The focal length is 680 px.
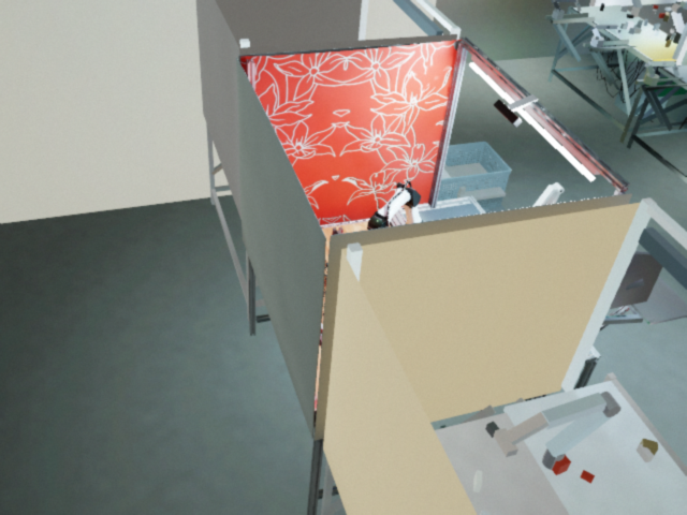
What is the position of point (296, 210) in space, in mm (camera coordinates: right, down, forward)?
(-158, -158, 2321)

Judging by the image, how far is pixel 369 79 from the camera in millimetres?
3169

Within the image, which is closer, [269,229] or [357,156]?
[269,229]

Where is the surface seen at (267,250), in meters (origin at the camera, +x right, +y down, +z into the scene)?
(-0.322, -0.030, 2.907)

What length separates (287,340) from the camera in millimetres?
2805

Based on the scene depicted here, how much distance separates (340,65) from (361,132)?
1.240ft

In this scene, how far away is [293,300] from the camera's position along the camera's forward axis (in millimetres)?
2572

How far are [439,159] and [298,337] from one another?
1452 millimetres

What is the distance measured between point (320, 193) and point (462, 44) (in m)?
1.00

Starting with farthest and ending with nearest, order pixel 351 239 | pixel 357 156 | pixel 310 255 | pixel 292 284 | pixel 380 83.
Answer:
pixel 357 156 → pixel 380 83 → pixel 292 284 → pixel 310 255 → pixel 351 239

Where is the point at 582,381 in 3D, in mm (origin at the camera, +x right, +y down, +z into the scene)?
(1080, 560, 3092)

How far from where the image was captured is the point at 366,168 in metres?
3.50

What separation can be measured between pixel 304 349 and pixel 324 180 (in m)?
1.19

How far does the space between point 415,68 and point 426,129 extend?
13.85 inches

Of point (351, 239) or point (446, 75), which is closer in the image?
point (351, 239)

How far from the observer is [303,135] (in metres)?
3.25

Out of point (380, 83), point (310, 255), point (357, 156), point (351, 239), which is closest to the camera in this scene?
point (351, 239)

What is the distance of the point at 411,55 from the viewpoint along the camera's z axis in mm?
3168

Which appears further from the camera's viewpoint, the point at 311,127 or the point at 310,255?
the point at 311,127

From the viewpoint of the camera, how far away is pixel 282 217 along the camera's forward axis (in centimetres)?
254.9

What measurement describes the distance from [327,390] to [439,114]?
1.62 m

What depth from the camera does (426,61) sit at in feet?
10.56

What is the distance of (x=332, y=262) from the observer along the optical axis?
2.07 meters
